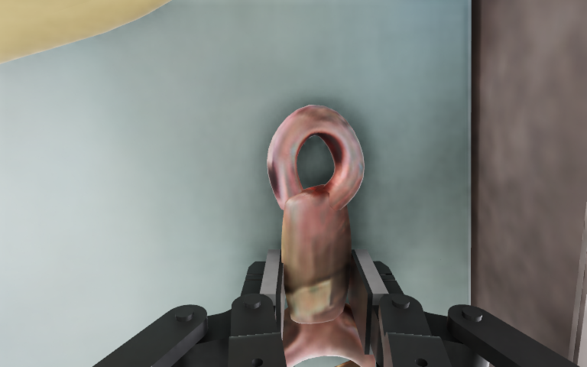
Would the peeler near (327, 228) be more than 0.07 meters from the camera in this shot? Yes.
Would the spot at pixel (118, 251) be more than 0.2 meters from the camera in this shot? No.
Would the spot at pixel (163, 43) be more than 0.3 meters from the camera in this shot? No.
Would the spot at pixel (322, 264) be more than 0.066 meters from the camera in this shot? Yes.
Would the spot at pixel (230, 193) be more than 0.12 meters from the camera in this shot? Yes.
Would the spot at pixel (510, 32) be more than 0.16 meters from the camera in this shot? No.
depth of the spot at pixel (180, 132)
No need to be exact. 0.14 meters.
